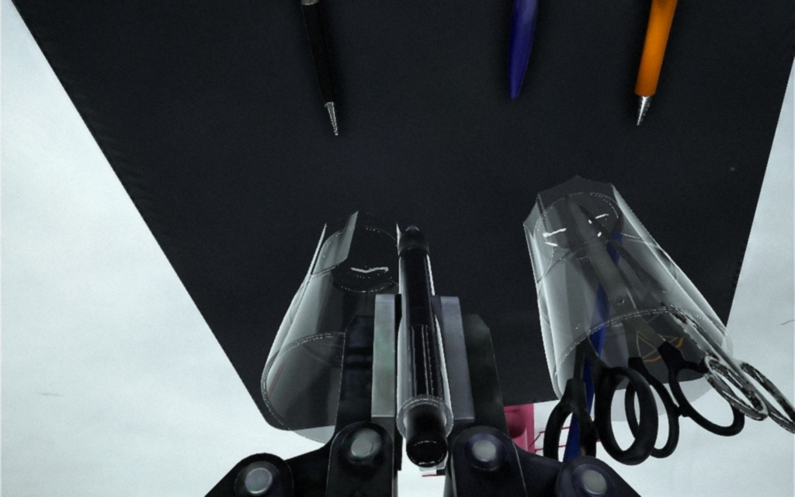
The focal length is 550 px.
How far to the left or right of where the gripper is pointing is the purple pen at pixel 519,24?
a. left by 52mm b. right by 52mm
Answer:
b
How far to the left or right of where the gripper is pointing is the steel scissors at pixel 720,361?
a. right by 125mm b. left by 125mm
Answer:
a
How far to the left or right of where the gripper is pointing is the black scissors at pixel 648,432?
a. right by 88mm b. left by 88mm
Answer:
a
